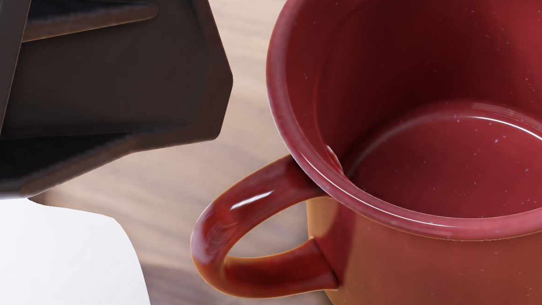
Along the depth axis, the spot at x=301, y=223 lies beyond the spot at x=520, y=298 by 5.8 cm.
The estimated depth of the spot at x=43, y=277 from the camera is 36.7 cm.
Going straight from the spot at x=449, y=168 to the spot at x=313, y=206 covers 5.9 cm.
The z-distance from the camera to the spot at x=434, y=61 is 39.0 cm.
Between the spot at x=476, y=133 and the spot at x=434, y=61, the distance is 2.8 cm.
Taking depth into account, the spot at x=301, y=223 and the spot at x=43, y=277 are 7.5 cm apart.
